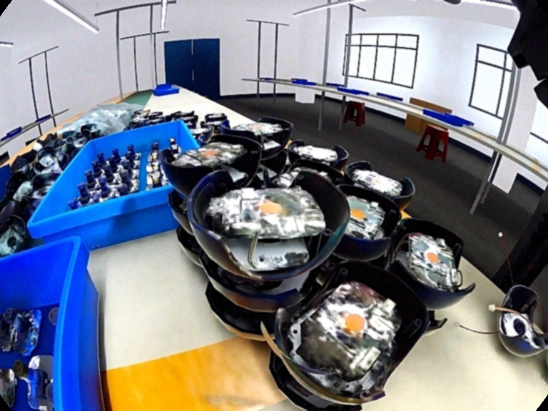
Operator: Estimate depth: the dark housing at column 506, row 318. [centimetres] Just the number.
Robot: 13.0
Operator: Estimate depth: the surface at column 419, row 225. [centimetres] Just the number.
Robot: 17.5
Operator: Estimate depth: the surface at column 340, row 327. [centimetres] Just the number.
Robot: 10.2
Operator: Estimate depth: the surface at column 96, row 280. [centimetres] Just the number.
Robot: 19.4
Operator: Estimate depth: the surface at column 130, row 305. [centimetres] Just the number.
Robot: 17.7
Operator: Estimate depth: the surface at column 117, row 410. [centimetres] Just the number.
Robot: 9.2
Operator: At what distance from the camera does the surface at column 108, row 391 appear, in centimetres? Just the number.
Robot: 10.3
